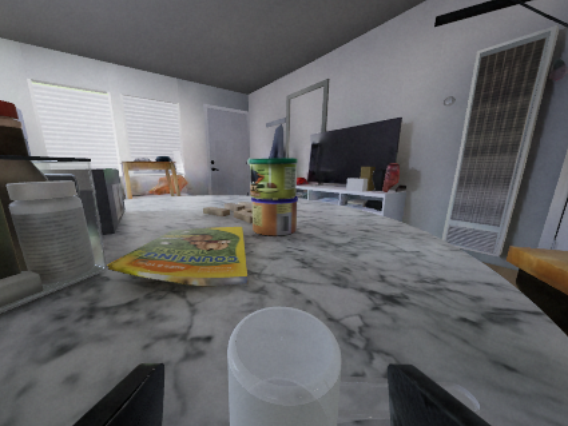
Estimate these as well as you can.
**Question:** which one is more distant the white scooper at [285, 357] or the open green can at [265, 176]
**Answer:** Farther: the open green can

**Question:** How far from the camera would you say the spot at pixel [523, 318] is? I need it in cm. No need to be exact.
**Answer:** The camera is 18 cm from the spot at pixel [523, 318].

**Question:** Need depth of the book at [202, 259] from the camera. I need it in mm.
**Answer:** 235 mm.

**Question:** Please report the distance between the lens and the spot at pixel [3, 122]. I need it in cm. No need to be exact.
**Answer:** 18 cm.

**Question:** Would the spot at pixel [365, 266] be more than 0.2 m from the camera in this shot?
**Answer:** Yes

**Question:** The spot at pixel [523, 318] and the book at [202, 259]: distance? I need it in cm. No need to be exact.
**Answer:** Approximately 29 cm.

